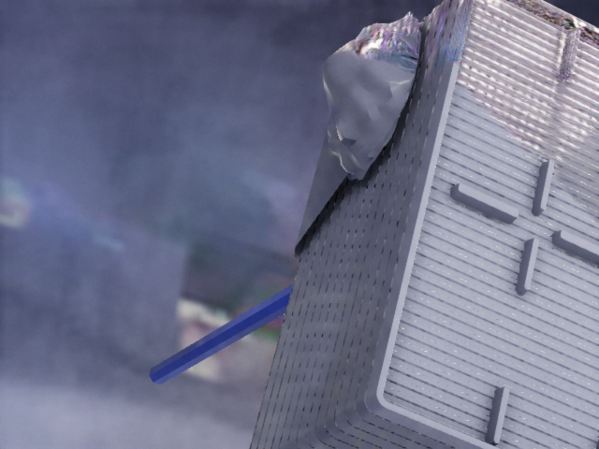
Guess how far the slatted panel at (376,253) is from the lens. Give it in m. 1.39 metres.
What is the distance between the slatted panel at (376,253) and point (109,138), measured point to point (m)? 0.79 metres.
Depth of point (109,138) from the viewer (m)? 2.12 metres.
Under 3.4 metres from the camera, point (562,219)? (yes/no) Yes.
